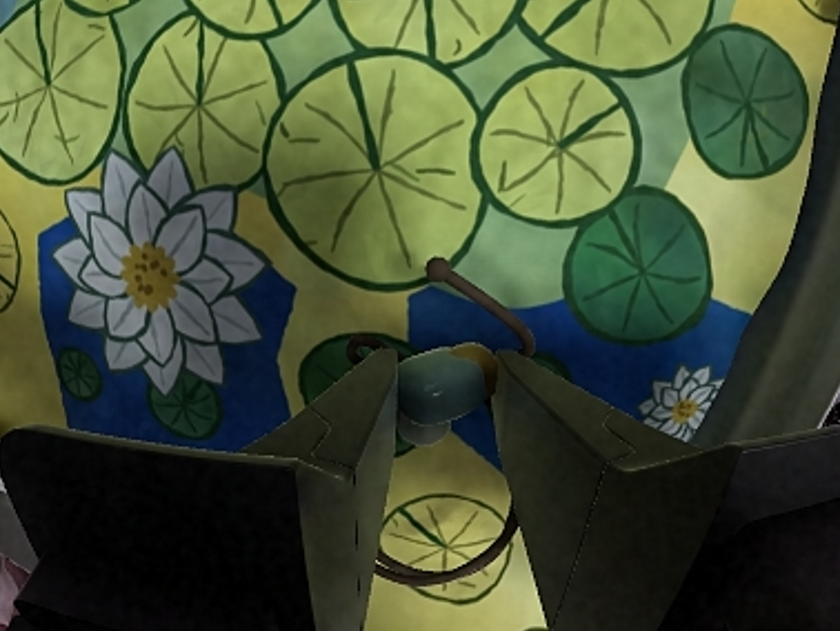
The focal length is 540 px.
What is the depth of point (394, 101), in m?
0.123
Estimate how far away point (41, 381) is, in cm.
14.4
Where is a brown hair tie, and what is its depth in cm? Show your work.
Pixel: (450, 376)
Endpoints: (446, 346), (446, 433)
Apparent size = 433 - 346 = 87 px
True size: about 1.7 cm
Distance from the camera = focal length * true size / apparent size = 540 * 1.7 / 87 = 10.6 cm
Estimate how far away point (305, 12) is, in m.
0.119
